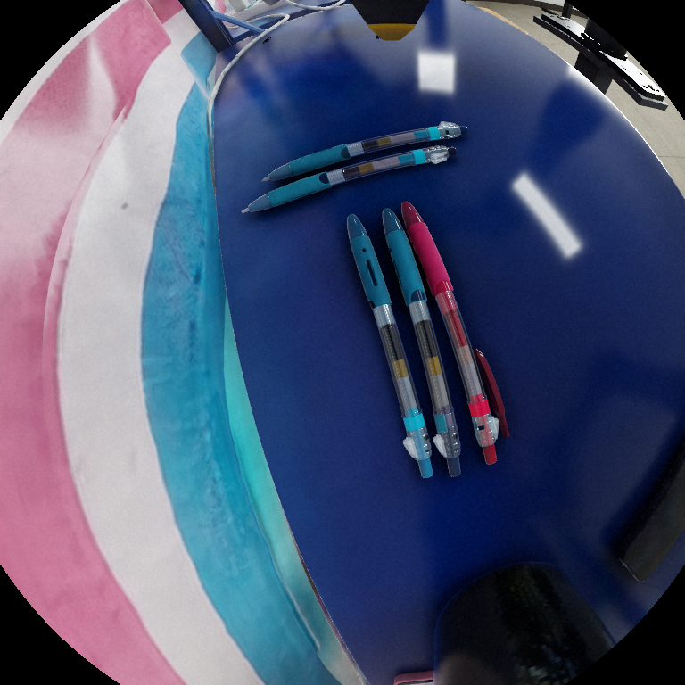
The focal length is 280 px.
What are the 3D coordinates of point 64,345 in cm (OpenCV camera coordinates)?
(-14.1, 0.2, 9.3)

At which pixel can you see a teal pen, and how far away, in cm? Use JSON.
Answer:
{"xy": [377, 289], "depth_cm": 13.4}

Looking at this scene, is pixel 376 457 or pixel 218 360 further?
pixel 218 360

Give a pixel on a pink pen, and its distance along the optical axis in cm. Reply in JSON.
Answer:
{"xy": [469, 380], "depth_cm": 12.0}

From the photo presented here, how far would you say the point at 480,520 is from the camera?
117 millimetres

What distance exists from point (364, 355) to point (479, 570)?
0.147m

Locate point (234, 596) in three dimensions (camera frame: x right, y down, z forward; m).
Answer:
(-0.078, 0.183, 0.133)

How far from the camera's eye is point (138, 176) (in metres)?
0.128

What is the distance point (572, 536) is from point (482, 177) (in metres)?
0.228

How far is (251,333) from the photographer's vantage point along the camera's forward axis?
16.2 centimetres

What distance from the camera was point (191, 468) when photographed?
0.503ft

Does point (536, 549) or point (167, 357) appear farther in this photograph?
point (167, 357)

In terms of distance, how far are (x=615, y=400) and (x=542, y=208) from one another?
12.2cm

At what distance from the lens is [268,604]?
15.5 centimetres

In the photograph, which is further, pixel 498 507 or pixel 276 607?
pixel 276 607

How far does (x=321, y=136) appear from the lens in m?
0.169

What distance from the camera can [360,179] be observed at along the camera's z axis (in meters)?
0.157

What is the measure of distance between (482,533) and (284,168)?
0.253 meters

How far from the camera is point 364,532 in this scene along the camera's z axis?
132mm
